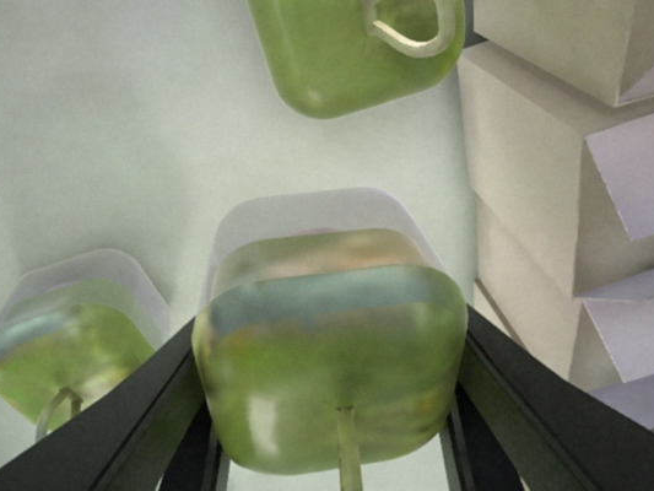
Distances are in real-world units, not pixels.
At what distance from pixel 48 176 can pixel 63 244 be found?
0.026 meters

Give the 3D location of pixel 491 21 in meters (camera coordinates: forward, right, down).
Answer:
(0.132, 0.046, -0.063)

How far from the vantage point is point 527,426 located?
0.187 ft

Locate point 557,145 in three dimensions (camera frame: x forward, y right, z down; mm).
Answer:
(106, 52, -23)

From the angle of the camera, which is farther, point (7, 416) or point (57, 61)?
point (7, 416)

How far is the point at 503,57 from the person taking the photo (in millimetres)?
135

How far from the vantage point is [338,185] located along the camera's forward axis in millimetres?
169

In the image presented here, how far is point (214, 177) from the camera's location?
0.519 ft

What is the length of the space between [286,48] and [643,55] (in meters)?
0.081

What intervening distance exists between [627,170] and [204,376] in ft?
0.299

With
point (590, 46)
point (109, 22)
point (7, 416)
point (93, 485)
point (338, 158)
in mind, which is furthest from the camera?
point (7, 416)

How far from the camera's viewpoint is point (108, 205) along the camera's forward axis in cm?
15.7

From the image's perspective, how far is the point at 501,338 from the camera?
8.0cm

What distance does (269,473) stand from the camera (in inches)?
3.41

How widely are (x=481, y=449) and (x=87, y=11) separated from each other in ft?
0.453

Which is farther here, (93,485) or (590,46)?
(590,46)

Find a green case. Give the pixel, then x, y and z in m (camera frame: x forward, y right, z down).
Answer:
(274, 413), at (0.074, -0.008, 0.026)

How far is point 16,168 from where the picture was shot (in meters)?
0.145
